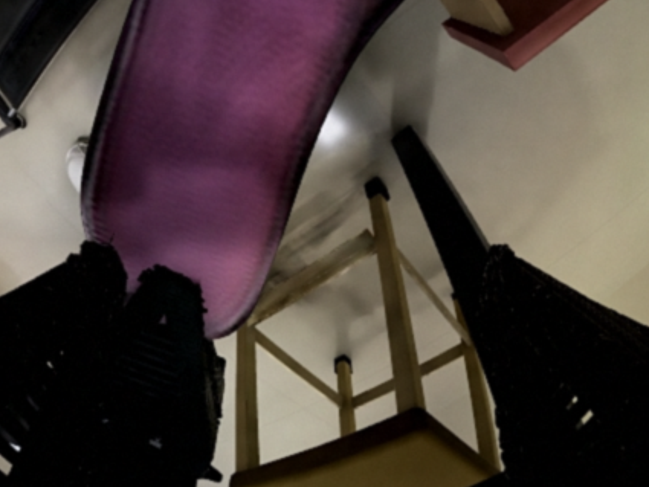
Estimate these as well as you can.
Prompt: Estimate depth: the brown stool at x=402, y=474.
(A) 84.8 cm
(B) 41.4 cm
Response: (B)

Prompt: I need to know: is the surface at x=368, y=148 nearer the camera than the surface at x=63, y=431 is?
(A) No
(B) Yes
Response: (A)

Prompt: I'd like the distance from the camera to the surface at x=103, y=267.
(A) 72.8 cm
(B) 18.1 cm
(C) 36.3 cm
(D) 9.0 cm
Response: (D)

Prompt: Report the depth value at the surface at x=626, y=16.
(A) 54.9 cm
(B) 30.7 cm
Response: (A)

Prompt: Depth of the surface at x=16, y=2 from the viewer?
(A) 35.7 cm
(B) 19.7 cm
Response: (A)

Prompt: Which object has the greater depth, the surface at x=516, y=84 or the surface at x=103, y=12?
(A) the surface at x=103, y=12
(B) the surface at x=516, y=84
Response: (B)

